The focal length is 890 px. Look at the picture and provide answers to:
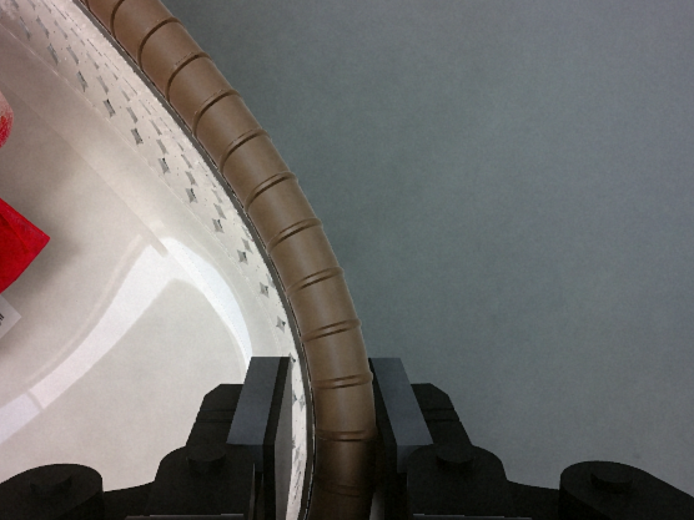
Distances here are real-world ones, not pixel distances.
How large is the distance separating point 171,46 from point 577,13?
11.84 inches

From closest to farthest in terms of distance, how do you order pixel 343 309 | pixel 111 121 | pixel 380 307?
pixel 343 309 → pixel 111 121 → pixel 380 307

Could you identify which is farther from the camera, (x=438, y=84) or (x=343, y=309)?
(x=438, y=84)

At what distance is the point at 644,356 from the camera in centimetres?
38.0

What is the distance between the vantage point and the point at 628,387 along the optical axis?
379mm

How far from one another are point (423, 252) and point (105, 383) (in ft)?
0.523

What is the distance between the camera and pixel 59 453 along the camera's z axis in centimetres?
27.5

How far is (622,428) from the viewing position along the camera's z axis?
0.378 metres

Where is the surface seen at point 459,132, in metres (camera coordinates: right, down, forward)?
(0.049, -0.055, 0.390)

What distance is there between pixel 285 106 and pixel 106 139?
0.404 ft

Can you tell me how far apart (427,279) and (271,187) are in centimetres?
26.2

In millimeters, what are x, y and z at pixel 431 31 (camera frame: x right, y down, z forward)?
(37, -100, 393)

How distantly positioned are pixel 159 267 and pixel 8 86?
7.8 cm

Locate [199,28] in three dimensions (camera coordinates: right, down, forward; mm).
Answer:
(-66, -104, 397)

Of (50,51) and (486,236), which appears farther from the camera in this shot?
(486,236)

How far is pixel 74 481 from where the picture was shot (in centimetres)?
10.8

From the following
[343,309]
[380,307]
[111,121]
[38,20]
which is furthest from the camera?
[380,307]

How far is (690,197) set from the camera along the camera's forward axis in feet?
1.260

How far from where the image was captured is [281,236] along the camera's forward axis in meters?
0.127

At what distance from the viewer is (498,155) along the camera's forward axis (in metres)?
0.388

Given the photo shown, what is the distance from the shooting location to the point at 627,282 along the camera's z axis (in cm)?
38.2

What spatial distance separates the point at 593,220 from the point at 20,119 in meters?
0.234

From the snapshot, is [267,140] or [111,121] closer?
[267,140]
